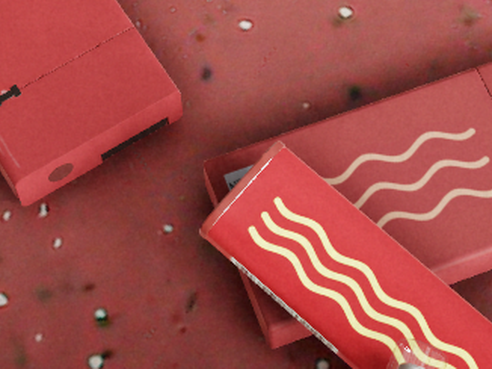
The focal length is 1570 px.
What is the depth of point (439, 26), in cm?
30.3
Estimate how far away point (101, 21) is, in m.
0.29
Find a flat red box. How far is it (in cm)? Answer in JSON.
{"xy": [27, 73], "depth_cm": 28.9}
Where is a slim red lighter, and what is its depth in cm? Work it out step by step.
Location: (376, 307)
Edges: (329, 347), (409, 252)
Span in the image = sqrt((409 - 329)^2 + (347 - 252)^2) = 124 px
Real span ≈ 2.0 cm
Depth = focal length * real span / span in the image = 1570 * 2.0 / 124 = 25.3 cm
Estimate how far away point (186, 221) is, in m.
0.28
